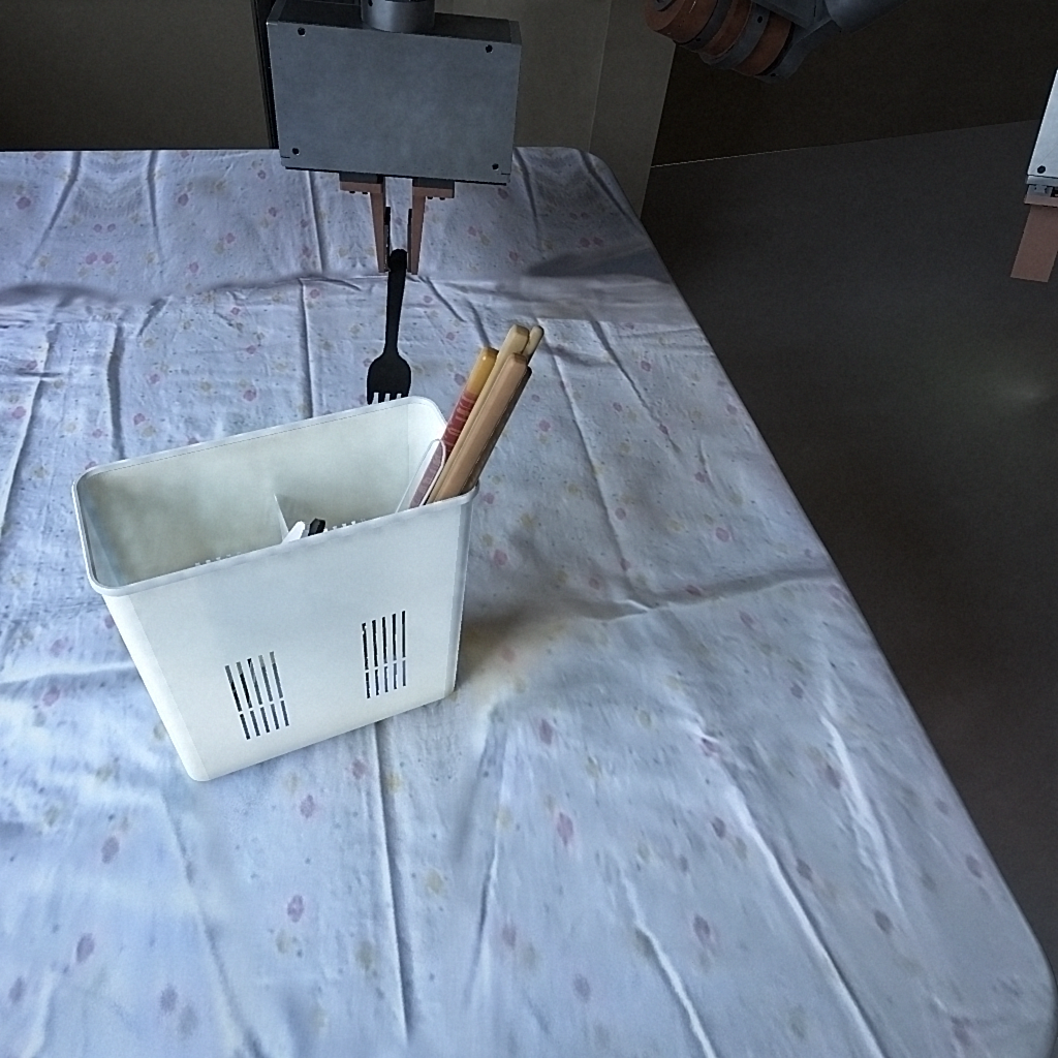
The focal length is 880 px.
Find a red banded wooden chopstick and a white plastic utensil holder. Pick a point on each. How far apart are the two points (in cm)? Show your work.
Red banded wooden chopstick: pixel (461, 408), depth ≈ 33.3 cm
White plastic utensil holder: pixel (154, 601), depth ≈ 32.4 cm
Difference in the image plane ≈ 13.3 cm
Depth difference = 33.3 - 32.4 = 0.9 cm
Straight-line distance = sqrt(difference in the image plane^2 + depth difference^2) = sqrt(13.3^2 + 0.9^2) = 13.3 cm
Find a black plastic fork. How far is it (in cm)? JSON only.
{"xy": [386, 373], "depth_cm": 56.2}
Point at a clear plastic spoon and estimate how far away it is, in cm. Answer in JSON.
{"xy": [436, 456], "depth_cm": 33.7}
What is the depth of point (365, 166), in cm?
55.3
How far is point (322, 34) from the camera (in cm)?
49.7
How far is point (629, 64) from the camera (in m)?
1.48
